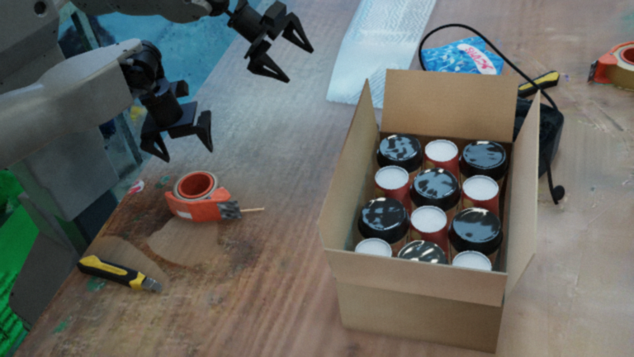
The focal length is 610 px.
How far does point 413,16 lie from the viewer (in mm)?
1637

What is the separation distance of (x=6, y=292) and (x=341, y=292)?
1.573m

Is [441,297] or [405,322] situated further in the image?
[405,322]

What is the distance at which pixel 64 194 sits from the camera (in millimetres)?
1386

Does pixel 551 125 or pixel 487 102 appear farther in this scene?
pixel 551 125

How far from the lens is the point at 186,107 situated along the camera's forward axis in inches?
45.42

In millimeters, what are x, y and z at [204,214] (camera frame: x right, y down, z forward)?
(-222, 71, 1202)

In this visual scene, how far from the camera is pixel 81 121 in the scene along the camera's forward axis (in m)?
0.998

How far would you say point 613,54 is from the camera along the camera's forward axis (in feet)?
4.464

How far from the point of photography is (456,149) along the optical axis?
1063mm

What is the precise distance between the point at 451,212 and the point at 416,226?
9.3 cm

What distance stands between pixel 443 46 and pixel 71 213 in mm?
975

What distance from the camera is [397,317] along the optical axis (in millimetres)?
945

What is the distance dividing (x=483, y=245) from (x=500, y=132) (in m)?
0.257

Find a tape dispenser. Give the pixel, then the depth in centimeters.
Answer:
[186,207], 119.4 centimeters

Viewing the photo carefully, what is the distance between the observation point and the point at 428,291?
0.861m

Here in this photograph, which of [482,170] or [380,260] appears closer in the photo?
[380,260]

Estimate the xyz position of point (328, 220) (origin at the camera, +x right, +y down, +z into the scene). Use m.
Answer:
(0.016, 0.060, 0.874)
